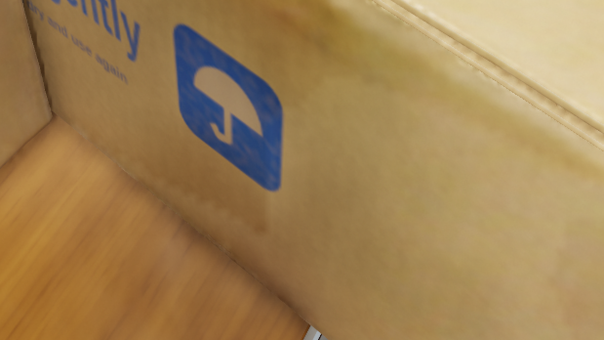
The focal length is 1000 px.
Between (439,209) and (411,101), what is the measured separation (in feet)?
0.116

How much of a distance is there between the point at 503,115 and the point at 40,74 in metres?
0.239

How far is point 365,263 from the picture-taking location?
0.324 meters

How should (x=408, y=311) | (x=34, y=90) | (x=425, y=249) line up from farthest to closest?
(x=34, y=90) > (x=408, y=311) > (x=425, y=249)

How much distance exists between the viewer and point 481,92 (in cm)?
23.9

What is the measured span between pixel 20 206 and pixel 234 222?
9.9 centimetres

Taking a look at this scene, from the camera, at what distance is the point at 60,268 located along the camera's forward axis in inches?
15.52

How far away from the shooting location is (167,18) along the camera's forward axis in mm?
325

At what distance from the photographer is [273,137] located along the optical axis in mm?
320

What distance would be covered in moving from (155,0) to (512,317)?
149 mm

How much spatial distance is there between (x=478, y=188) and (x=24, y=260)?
0.686 ft

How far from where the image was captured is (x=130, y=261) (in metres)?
0.398

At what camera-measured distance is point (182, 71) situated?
33.8 cm

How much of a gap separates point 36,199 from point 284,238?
12.1 cm

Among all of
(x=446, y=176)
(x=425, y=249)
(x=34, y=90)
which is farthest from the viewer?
(x=34, y=90)

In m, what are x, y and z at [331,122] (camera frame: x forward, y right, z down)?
(0.292, 0.008, -0.014)

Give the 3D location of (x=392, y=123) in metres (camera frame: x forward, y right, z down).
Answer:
(0.271, 0.024, -0.012)

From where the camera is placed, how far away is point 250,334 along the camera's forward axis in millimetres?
379

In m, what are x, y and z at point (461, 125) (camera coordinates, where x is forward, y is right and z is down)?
(0.251, 0.039, -0.011)

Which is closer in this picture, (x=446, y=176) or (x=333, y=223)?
(x=446, y=176)

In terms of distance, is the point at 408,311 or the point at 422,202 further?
the point at 408,311

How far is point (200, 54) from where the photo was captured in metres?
0.323

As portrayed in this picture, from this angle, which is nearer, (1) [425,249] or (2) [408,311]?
(1) [425,249]
